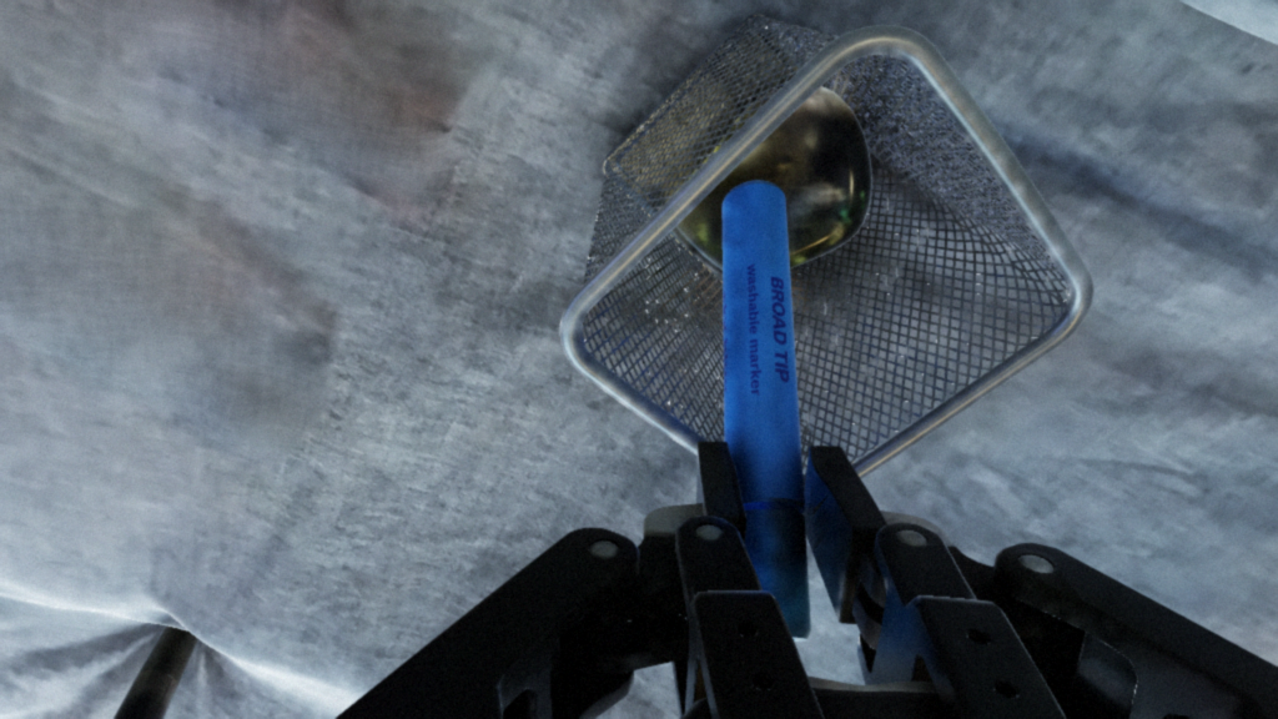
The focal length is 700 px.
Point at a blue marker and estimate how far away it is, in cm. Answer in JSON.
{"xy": [753, 267], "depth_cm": 18.3}
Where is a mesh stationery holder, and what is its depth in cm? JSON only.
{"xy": [793, 92], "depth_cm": 12.9}
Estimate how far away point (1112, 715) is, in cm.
10.9
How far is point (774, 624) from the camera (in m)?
0.092
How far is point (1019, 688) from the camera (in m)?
0.083
